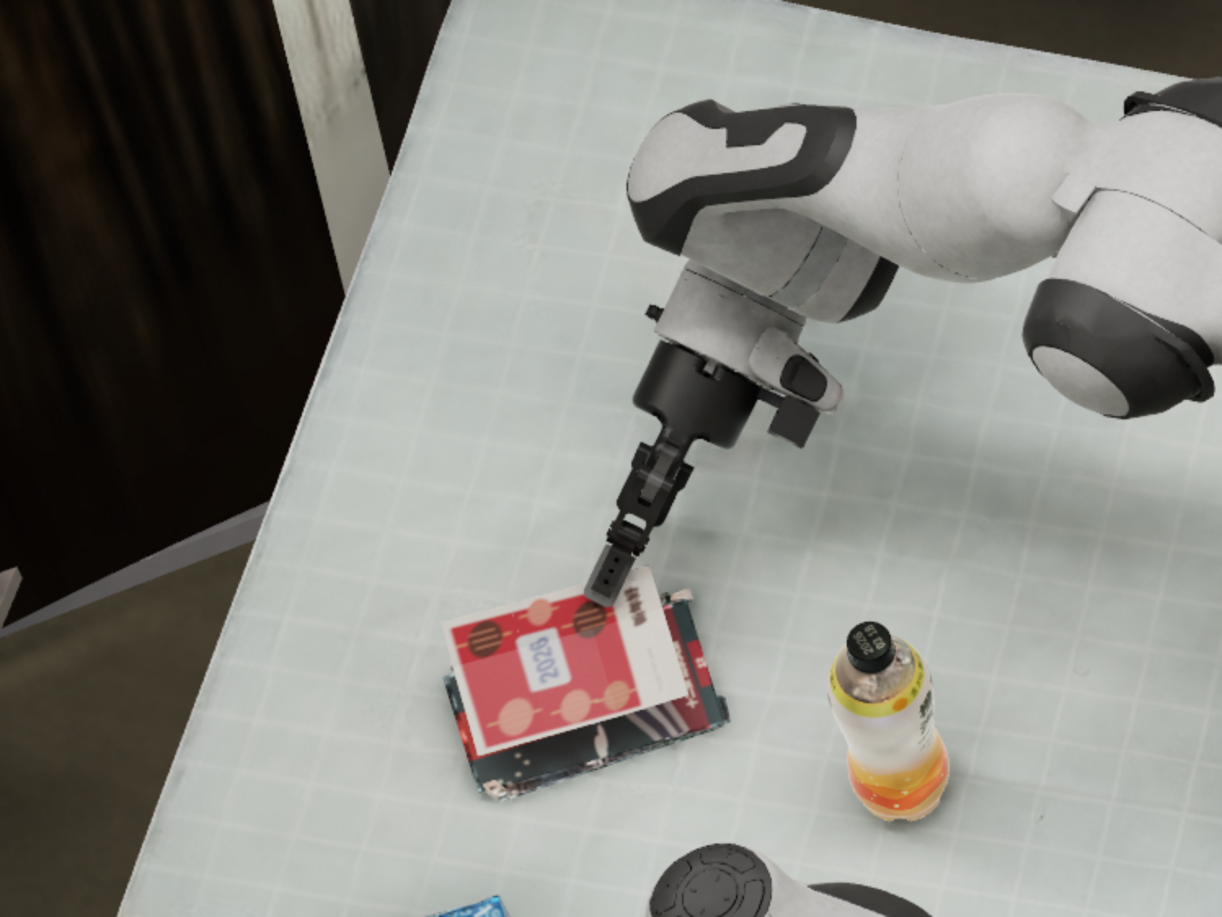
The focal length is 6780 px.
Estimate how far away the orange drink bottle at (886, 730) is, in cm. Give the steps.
Physical span ~ 5.7 cm
Endpoints: (845, 740), (933, 721)
Span in the image = sqrt((933 - 845)**2 + (740 - 721)**2) = 90 px
Depth = focal length * physical span / span in the image = 6780 * 5.7 / 90 = 429.4 cm
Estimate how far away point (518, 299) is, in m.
4.652
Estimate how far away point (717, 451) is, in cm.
457.5
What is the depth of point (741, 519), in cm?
455.0
